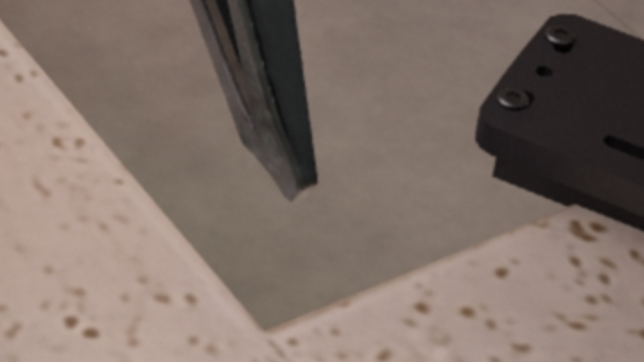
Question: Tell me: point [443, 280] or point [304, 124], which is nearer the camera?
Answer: Between point [443, 280] and point [304, 124], the one closer to the camera is point [304, 124].

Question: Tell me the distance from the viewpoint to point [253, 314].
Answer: Point [253, 314] is at a depth of 168 cm.

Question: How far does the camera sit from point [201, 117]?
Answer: The scene depth at point [201, 117] is 187 cm.

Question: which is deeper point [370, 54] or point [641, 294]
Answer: Of point [370, 54] and point [641, 294], the one with the larger depth is point [370, 54].

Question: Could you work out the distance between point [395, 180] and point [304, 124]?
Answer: The distance from point [395, 180] to point [304, 124] is 154 cm.

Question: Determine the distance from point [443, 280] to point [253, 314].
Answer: As the crow flies, point [443, 280] to point [253, 314] is 111 cm.

